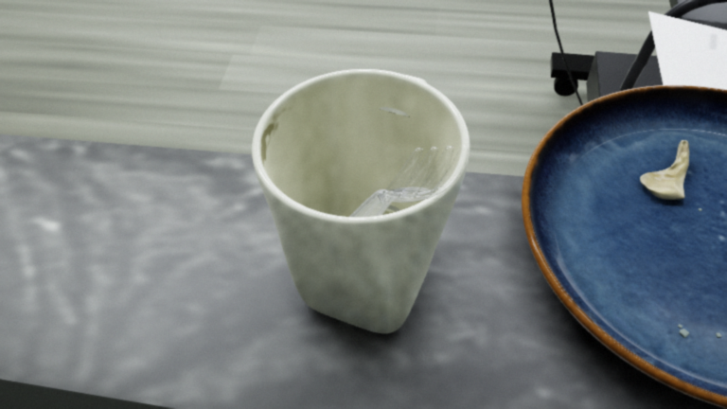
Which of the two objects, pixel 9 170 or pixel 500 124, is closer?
pixel 9 170

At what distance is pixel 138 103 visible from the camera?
1.757 metres

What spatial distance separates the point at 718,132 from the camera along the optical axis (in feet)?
1.355

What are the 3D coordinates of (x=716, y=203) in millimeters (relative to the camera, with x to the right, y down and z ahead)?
(205, -1, 378)

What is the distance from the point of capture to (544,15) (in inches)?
77.20

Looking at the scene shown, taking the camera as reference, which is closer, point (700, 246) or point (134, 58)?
point (700, 246)

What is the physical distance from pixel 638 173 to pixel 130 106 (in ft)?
5.220

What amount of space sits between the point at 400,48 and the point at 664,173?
61.05 inches

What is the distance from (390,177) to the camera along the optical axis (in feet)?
1.104

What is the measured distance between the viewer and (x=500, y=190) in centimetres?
39.8

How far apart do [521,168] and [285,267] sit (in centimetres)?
127.9

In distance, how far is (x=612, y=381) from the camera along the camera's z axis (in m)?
0.318

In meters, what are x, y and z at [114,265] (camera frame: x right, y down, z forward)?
(-0.142, 0.035, 0.370)

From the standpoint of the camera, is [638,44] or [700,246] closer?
[700,246]

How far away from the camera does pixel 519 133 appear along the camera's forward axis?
5.397 ft

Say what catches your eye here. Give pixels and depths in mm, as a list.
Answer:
- clear plastic fork (435, 190): 236 mm
- food scrap (663, 186): 383 mm

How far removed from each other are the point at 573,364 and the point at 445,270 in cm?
8.2

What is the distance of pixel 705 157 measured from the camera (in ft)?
1.317
